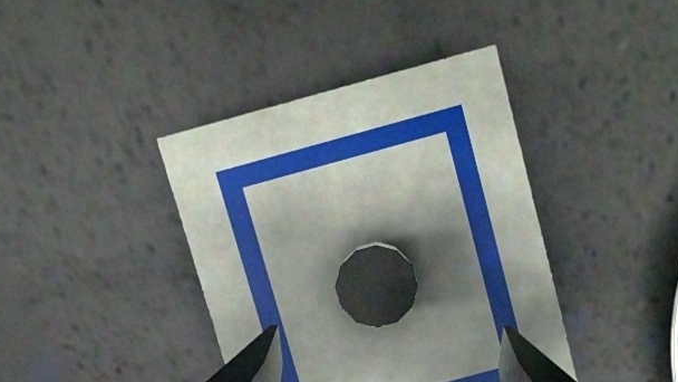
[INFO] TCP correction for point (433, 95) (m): right: 0.012; up: 0.036
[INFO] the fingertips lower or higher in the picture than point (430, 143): lower
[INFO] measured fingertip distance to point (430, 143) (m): 0.066
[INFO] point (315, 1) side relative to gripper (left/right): left
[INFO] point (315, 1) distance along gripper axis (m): 0.121
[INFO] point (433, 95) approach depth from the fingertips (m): 0.066
